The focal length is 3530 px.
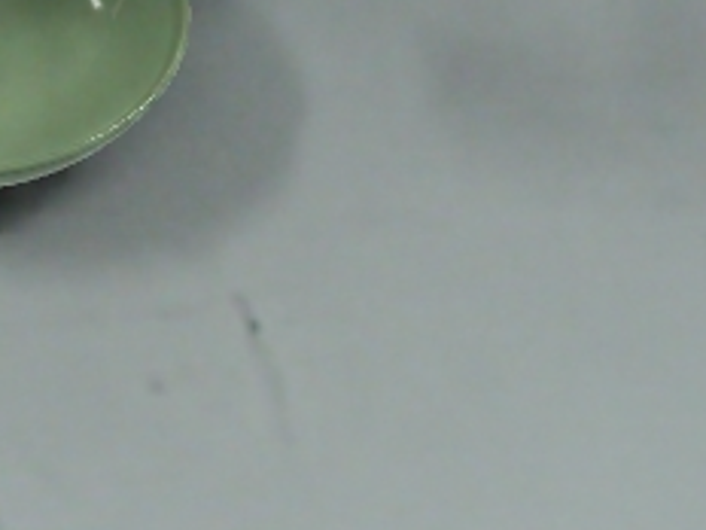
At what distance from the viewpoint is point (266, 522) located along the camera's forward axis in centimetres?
69.7

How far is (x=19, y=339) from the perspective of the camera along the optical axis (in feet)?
2.392

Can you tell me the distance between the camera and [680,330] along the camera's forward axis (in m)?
0.737

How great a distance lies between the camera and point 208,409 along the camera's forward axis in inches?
28.24

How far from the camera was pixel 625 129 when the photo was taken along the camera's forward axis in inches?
30.67

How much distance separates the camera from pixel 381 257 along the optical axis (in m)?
0.749

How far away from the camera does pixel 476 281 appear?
2.444 feet

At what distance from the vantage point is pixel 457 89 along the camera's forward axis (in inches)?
30.95
